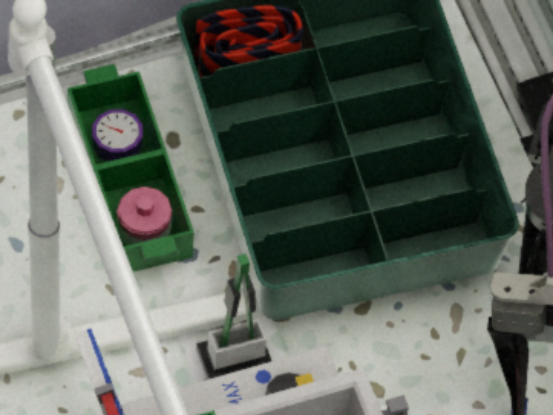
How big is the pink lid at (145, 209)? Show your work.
Actual size ≈ 4.6 cm
Edges: (119, 203), (169, 216)
Apparent size = √((169 - 119)² + (216 - 203)²) = 52 px
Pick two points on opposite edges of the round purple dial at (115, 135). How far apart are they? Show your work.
Actual size ≈ 4.6 cm
Edges: (91, 135), (142, 135)
Apparent size = 142 - 91 = 51 px
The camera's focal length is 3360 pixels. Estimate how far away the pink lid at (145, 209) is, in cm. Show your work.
Depth = focal length × actual size / apparent size = 3360 × 4.6 / 52 = 297.2 cm
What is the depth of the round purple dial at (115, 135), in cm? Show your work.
Depth = focal length × actual size / apparent size = 3360 × 4.6 / 51 = 303.1 cm
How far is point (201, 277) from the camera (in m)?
3.010
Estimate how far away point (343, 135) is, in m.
3.003
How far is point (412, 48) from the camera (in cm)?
308.3
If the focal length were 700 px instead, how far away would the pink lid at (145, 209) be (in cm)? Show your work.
Depth = focal length × actual size / apparent size = 700 × 4.6 / 52 = 61.9 cm
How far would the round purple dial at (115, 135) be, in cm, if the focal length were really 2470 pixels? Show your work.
Depth = focal length × actual size / apparent size = 2470 × 4.6 / 51 = 222.8 cm
